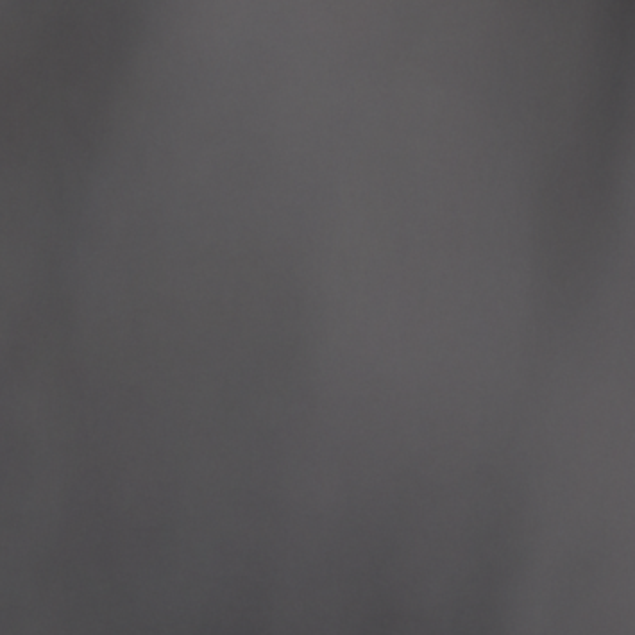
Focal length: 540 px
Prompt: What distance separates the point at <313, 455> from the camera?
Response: 15.3 centimeters

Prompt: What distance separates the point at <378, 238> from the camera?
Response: 15.9 centimeters

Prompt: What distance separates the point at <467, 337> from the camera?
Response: 15.0 centimeters

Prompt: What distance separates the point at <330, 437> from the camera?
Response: 15.3 centimeters

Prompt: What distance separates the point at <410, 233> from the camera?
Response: 15.8 centimeters

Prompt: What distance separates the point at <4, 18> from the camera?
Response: 19.2 centimeters

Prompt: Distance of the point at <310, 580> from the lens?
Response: 14.8 centimeters

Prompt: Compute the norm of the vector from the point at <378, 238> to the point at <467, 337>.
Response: 3.9 centimeters

